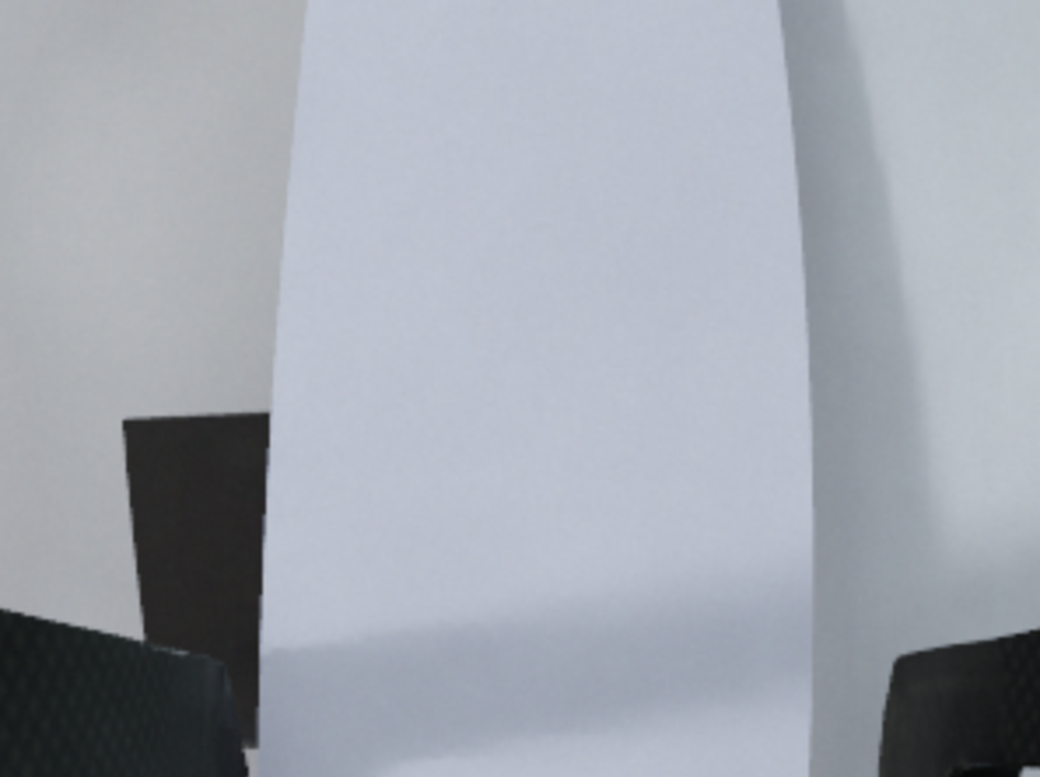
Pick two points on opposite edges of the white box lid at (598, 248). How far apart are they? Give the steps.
Real span ≈ 4.6 cm
Endpoints: (284, 241), (801, 253)
Span in the image = √((801 - 284)² + (253 - 241)²) = 517 px
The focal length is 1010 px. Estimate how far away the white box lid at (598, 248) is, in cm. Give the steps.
Depth = focal length · real span / span in the image = 1010 · 4.6 / 517 = 9.0 cm
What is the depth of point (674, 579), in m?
0.082
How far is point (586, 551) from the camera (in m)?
0.082
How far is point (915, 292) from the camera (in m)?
0.097
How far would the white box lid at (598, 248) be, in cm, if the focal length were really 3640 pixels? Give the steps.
Depth = focal length · real span / span in the image = 3640 · 4.6 / 517 = 32.4 cm
